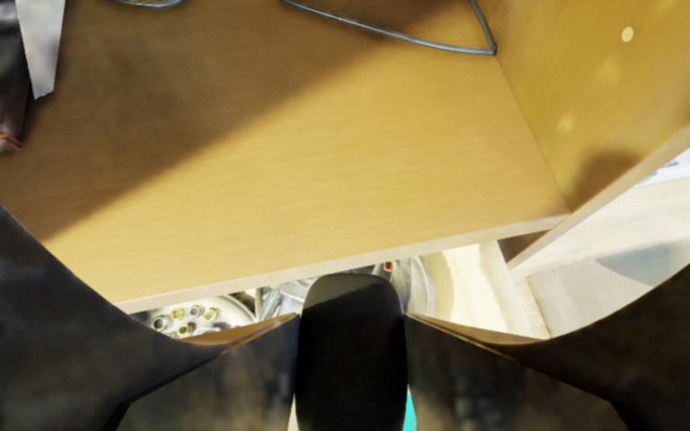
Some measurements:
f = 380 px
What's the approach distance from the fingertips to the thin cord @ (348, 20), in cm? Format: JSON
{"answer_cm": 17.8}

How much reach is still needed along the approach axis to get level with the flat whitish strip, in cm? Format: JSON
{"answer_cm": 17.9}

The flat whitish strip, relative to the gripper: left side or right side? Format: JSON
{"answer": "left"}

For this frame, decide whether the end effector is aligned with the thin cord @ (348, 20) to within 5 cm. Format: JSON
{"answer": false}

